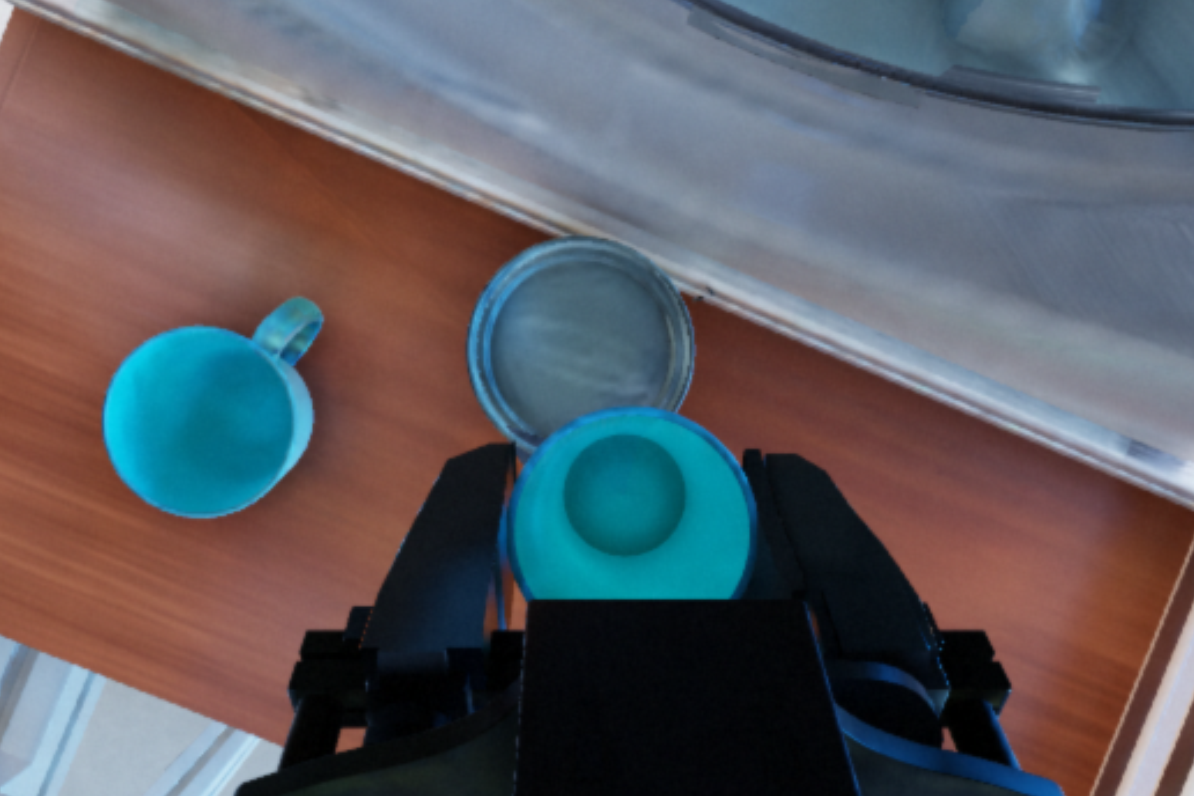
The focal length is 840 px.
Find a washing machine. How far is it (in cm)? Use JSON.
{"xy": [1088, 258], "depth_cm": 17.8}
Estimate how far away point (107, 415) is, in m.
0.24
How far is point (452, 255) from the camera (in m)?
0.29
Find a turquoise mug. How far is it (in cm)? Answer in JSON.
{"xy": [223, 399], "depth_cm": 28.8}
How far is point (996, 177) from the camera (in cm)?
18.5
